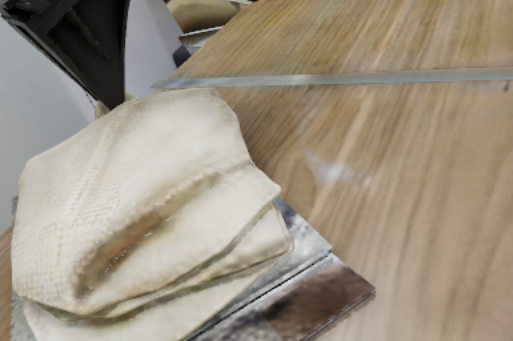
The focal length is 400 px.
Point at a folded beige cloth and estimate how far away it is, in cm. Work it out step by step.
Location: (183, 192)
Edges: (20, 302), (246, 149)
Apparent span = √((246 − 20)² + (302 − 149)²) = 273 px
Real span ≈ 12.5 cm
Depth = focal length × real span / apparent span = 400 × 12.5 / 273 = 18.3 cm
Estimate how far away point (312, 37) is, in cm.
38.3
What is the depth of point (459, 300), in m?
0.156
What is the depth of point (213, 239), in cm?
17.5
